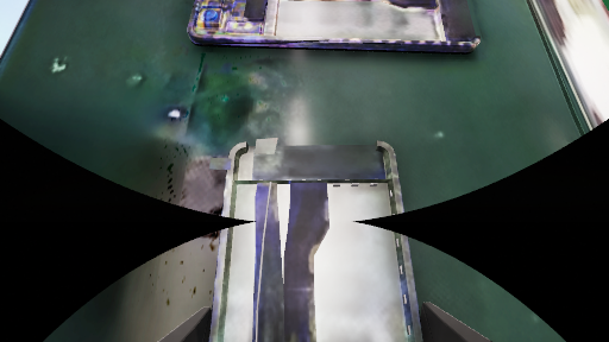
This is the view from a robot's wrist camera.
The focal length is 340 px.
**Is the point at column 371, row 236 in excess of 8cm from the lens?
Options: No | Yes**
Yes

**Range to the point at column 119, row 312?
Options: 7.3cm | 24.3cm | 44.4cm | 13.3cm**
13.3cm

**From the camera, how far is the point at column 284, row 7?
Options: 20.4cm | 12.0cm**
20.4cm

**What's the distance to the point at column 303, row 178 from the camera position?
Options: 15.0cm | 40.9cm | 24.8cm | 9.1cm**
15.0cm

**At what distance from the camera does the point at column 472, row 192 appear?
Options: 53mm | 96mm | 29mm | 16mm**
16mm

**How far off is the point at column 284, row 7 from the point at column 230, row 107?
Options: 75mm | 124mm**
75mm

